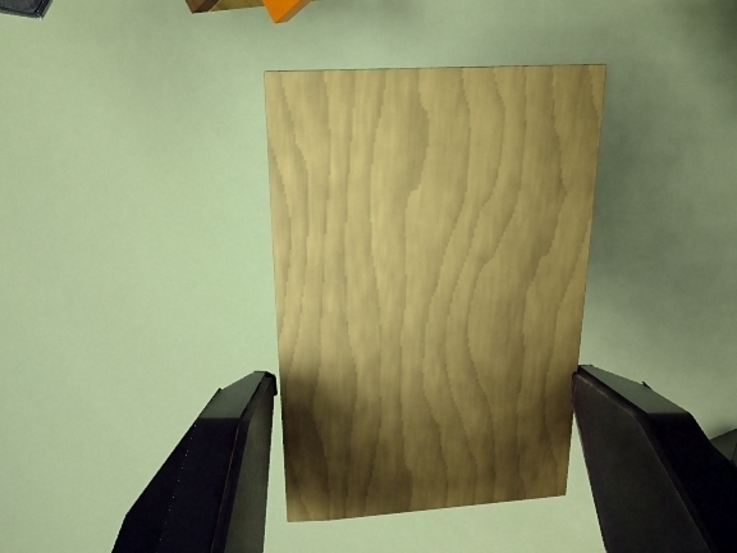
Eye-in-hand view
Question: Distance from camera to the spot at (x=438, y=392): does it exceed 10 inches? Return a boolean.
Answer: false

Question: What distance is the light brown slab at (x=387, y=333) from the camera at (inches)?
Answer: It's 4.5 inches away.

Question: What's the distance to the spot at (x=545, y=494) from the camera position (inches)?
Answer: Roughly 5.1 inches.

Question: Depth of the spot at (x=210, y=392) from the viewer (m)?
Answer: Somewhere near 0.441 metres.

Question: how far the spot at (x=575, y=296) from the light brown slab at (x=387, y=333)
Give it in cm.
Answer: My estimate is 3.4 centimetres.

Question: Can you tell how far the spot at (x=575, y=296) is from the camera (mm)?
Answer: Roughly 118 millimetres.

